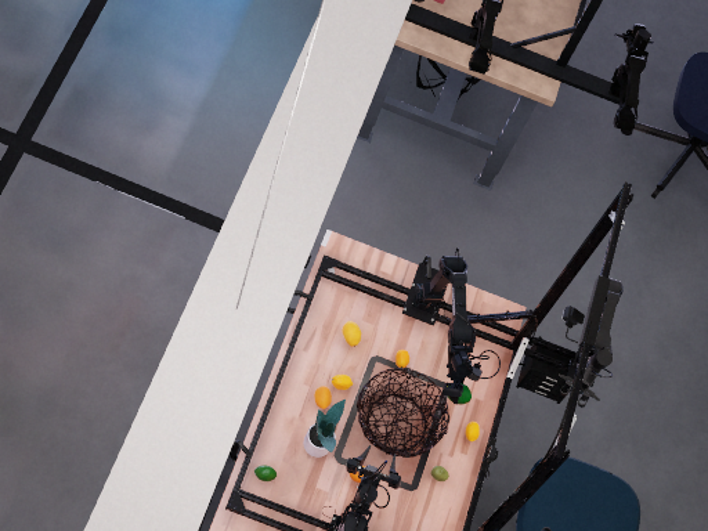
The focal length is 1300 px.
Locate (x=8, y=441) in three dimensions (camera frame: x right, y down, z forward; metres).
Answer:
(-1.316, 0.673, 4.958)

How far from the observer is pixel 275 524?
413.3 cm

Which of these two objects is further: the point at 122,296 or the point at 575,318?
the point at 122,296

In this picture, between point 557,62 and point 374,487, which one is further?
point 557,62

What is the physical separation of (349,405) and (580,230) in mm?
2008

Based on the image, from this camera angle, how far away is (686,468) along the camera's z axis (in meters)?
5.507

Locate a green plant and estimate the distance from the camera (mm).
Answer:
(324,436), 4255 mm

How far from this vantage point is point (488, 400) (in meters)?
4.527

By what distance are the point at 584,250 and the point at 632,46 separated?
58.29 inches

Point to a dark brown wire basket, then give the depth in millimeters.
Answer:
(360,418), 4269 millimeters

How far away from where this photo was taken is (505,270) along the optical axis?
19.027 ft

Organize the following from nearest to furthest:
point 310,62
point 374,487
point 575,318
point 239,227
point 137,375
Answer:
point 239,227 → point 310,62 → point 575,318 → point 374,487 → point 137,375

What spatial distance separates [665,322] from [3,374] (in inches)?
113.35

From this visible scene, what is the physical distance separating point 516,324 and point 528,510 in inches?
26.85

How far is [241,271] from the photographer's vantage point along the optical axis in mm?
2498

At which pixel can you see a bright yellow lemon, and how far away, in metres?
[351,336], 4.473 metres

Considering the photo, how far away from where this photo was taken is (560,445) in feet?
10.735

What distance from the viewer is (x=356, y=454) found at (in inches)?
170.28

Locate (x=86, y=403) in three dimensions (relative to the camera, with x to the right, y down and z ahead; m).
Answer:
(-1.049, 0.540, 5.096)

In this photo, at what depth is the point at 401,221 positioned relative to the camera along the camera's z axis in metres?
5.810
